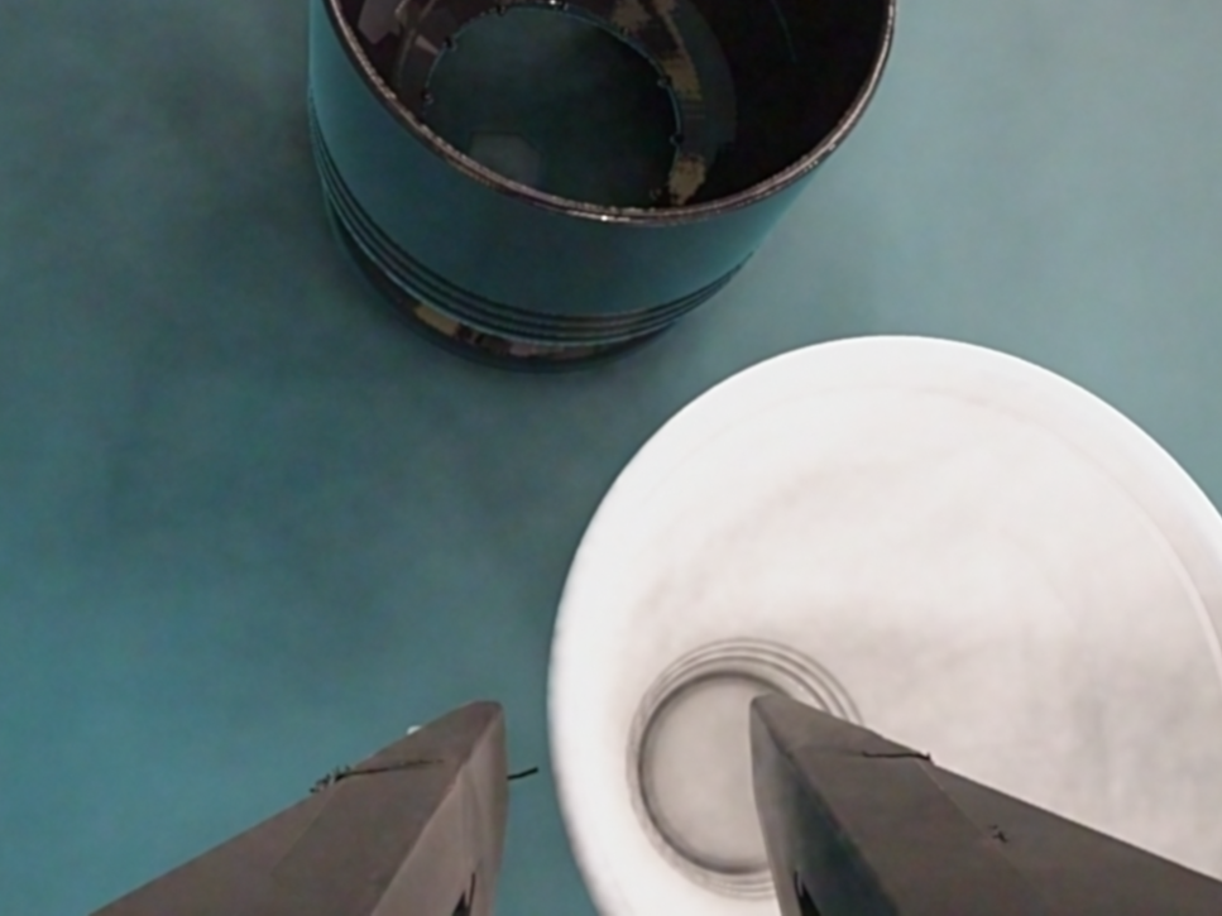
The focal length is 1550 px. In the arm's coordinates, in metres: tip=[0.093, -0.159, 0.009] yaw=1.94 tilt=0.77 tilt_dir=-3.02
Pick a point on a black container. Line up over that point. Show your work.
Black container: at (818, 48)
Spot straight below the gripper: (585, 715)
Gap right in the image ≈ 0.038 m
Gap up in the image ≈ 0.093 m
Image right, in the arm's axes = (cos(yaw), sin(yaw)) = (cos(1.94), sin(1.94)) = (-0.361, 0.933)
Image up, in the arm's axes = (-sin(yaw), cos(yaw)) = (-0.933, -0.361)
Move = gap right * image right + gap up * image up = 0.038 * (-0.361, 0.933) + 0.093 * (-0.933, -0.361) = (-0.100, 0.002) m
Goal = tip + move = (0.093, -0.159) + (-0.100, 0.002) = (-0.007, -0.157) m
Distance to move = sqrt((-0.100)^2 + 0.002^2) = 0.100 m
Lined up to begin with (within 0.02 m)? 0.100 >= 0.02, so no
